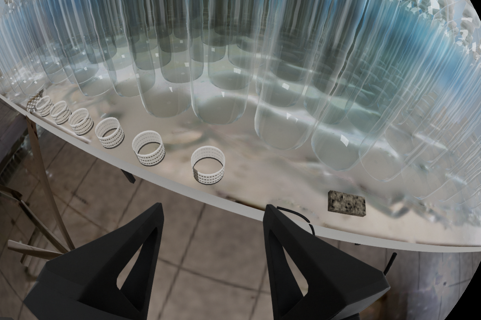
> How far in the gripper's pointing direction does the spot at [296, 212] lie beyond the fingertips?
A. 43.6 centimetres
B. 4.3 centimetres
C. 9.4 centimetres
D. 20.2 centimetres
B. 4.3 centimetres
> My fingers vs the water bottle at [345, 136]: how far apart, left to right?
A. right: 12.4 centimetres
B. left: 12.4 centimetres
A. right: 12.4 centimetres
> Give the sideways, vertical and forward/back distances from the fingertips to the white ring at [58, 115].
A. right: 23.5 centimetres, down: 2.8 centimetres, forward: 13.5 centimetres
B. left: 23.5 centimetres, down: 2.8 centimetres, forward: 13.5 centimetres
C. right: 23.5 centimetres, up: 2.8 centimetres, forward: 13.5 centimetres
D. left: 23.5 centimetres, up: 2.8 centimetres, forward: 13.5 centimetres
D. left: 23.5 centimetres, up: 2.8 centimetres, forward: 13.5 centimetres
> Relative to the claw's center line in the wrist camera, how far up or down is the water bottle at [345, 136]?
A. up: 2.1 centimetres
B. down: 2.1 centimetres
A. up: 2.1 centimetres
> Along the approach axis only, how far from the fingertips to the water bottle at [345, 136]?
A. 6.7 centimetres
B. 28.7 centimetres
C. 17.7 centimetres
D. 10.9 centimetres
A. 6.7 centimetres
> sideways + vertical offset from gripper axis to the spot at [351, 208]
A. left: 14.2 centimetres, up: 5.0 centimetres
B. left: 14.2 centimetres, down: 5.0 centimetres
C. right: 14.2 centimetres, up: 5.0 centimetres
D. right: 14.2 centimetres, down: 5.0 centimetres
D. right: 14.2 centimetres, down: 5.0 centimetres
